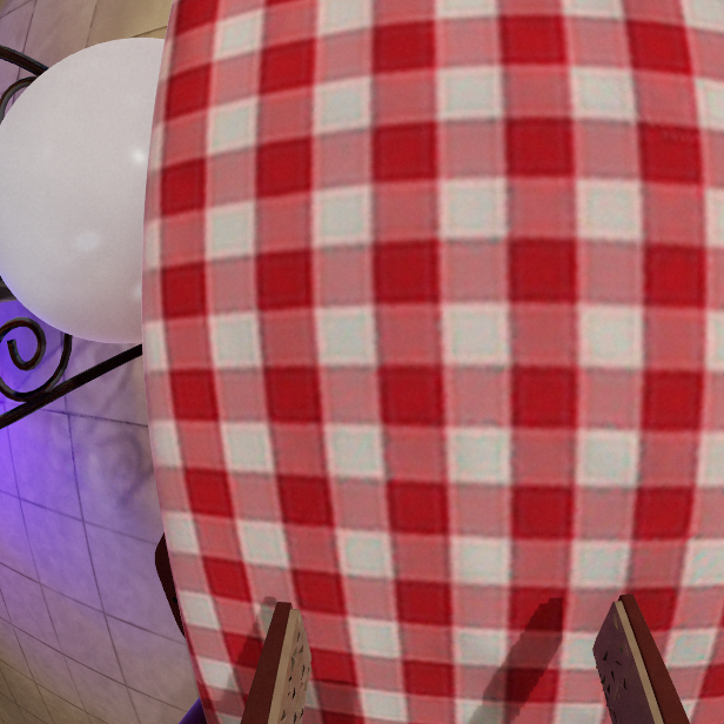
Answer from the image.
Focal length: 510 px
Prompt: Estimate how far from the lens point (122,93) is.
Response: 20.6 centimeters

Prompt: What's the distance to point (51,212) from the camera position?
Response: 20.6 centimeters

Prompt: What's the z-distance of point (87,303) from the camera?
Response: 24.0 centimeters

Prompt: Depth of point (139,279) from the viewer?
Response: 23.4 centimeters

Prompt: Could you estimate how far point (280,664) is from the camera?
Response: 9.5 centimeters

